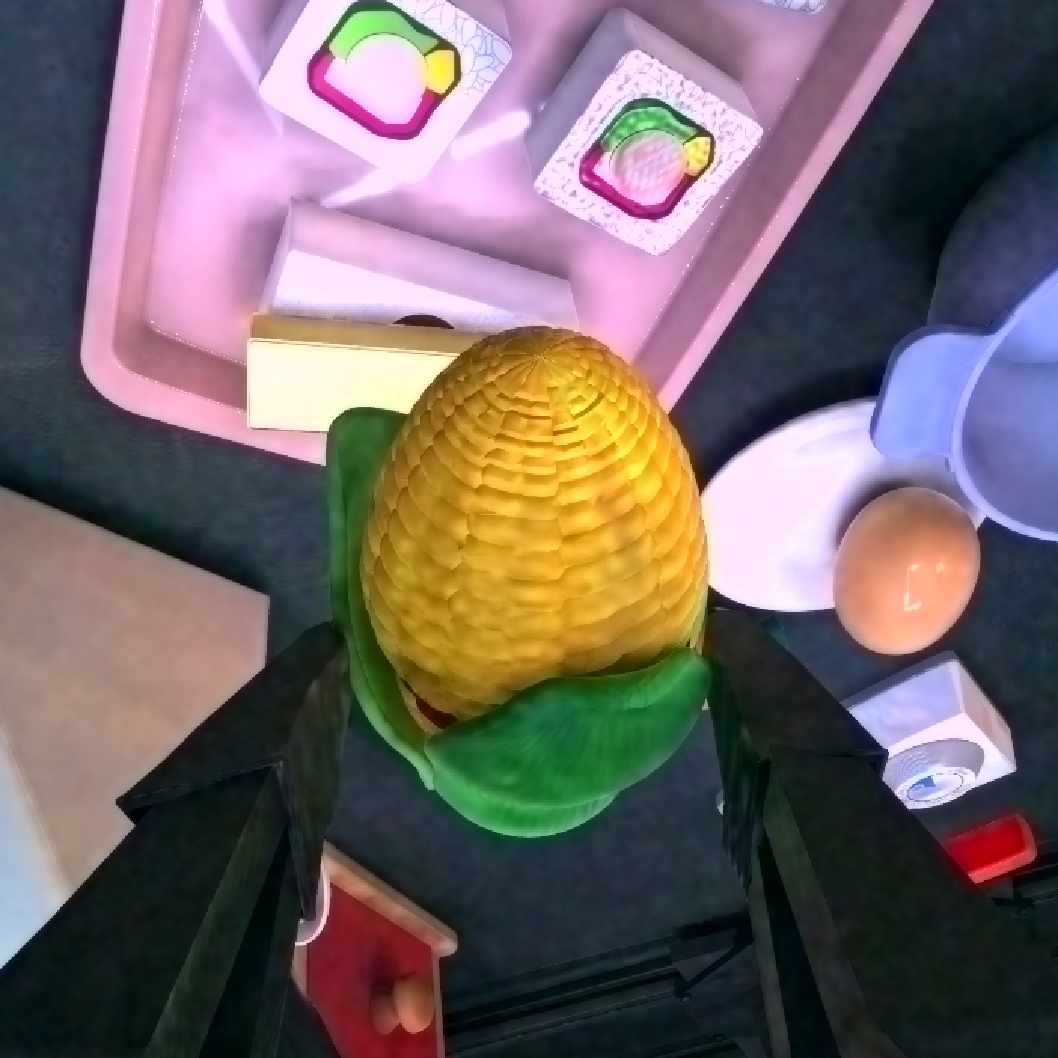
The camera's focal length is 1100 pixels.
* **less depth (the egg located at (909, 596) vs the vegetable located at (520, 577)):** the vegetable
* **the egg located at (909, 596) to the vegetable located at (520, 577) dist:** 25.2 cm
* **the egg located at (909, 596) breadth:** 4.1 cm
